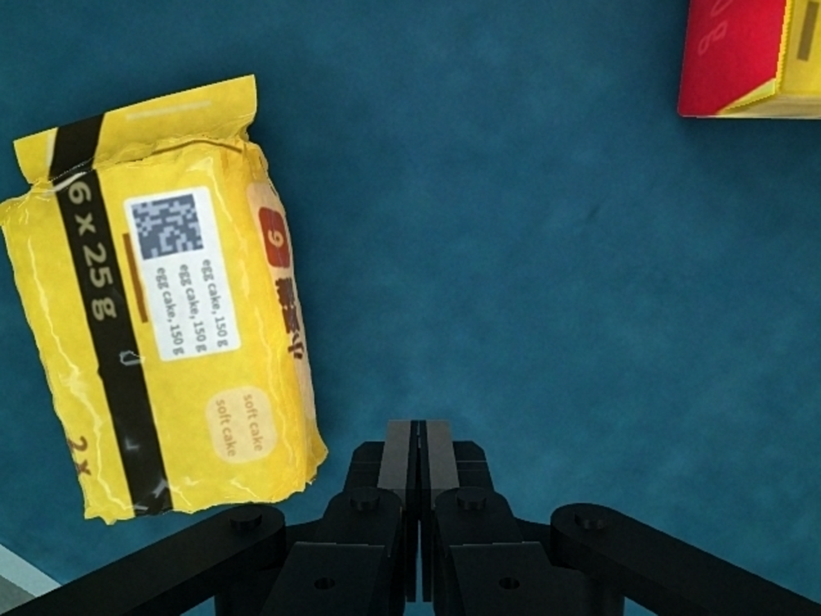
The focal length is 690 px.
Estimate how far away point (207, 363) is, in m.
0.234
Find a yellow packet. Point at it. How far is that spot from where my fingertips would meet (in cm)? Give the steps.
Where the fingertips would meet: pixel (418, 473), depth ≈ 15.2 cm
Yellow packet: pixel (173, 365), depth ≈ 23.4 cm
Ahead = object depth − fingertip depth = 23.4 − 15.2 = 8.2 cm
Right of the fingertips ≈ -8.1 cm
Down from the fingertips ≈ -1.7 cm
Total distance = √(ahead² + right² + down²) = √(8.2² + (-8.1)² + (-1.7)²) = 11.7 cm
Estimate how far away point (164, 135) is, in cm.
24.7
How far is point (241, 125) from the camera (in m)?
0.243
